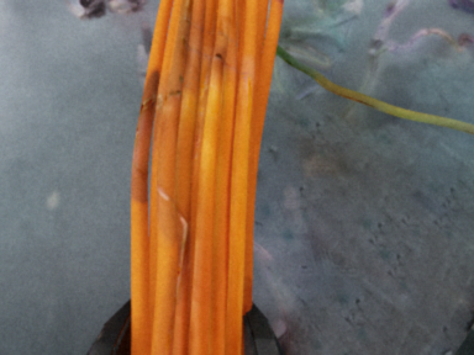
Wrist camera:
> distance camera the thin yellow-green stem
Looking through the camera, the thin yellow-green stem is about 0.191m away.
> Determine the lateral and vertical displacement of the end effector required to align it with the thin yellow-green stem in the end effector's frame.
For the TCP to aim directly at the thin yellow-green stem, the required in-plane correction is 0.169m to the right and 0.062m up.
